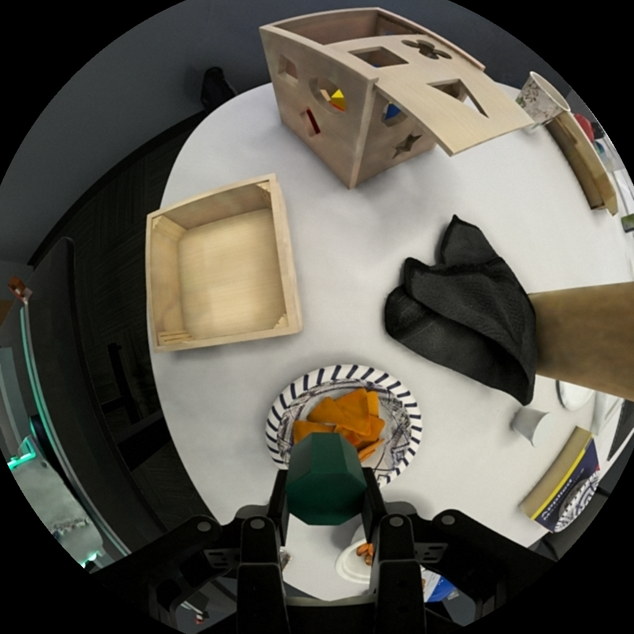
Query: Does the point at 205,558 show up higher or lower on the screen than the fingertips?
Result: lower
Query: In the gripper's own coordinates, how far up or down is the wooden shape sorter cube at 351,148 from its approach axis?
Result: up: 22.5 centimetres
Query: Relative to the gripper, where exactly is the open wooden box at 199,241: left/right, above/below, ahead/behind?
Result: left: 13.1 centimetres, up: 17.1 centimetres and forward: 11.7 centimetres
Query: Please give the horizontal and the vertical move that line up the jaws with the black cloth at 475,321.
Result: right: 12.8 centimetres and up: 8.4 centimetres
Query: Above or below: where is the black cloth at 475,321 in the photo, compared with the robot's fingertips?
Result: above
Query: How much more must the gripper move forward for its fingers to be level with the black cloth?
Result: ~6.2 centimetres
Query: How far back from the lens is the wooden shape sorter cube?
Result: ~15.7 centimetres
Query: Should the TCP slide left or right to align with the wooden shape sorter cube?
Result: right
